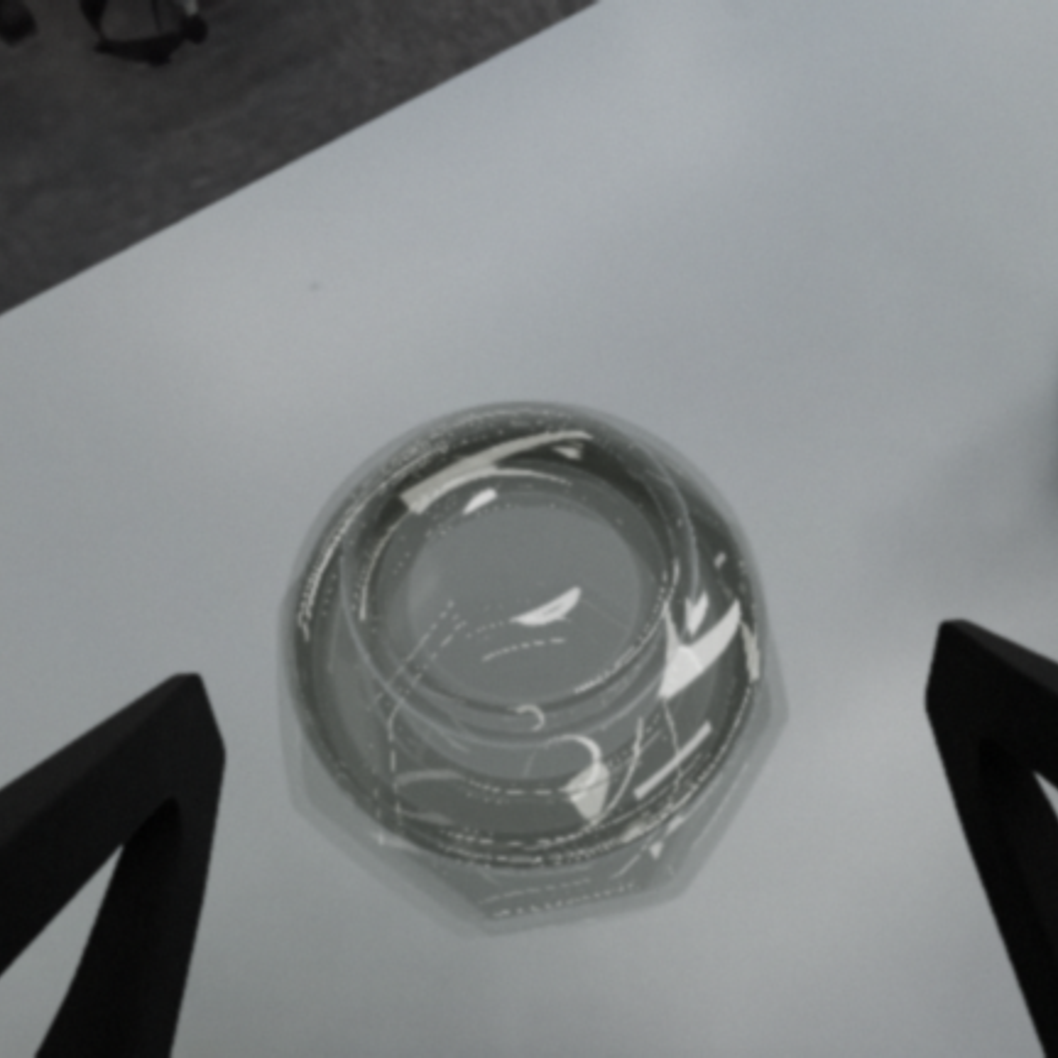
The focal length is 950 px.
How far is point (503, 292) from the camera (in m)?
0.394
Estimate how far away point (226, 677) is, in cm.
32.9
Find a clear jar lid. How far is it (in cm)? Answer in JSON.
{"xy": [589, 660], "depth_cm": 15.3}
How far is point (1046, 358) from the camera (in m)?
0.386
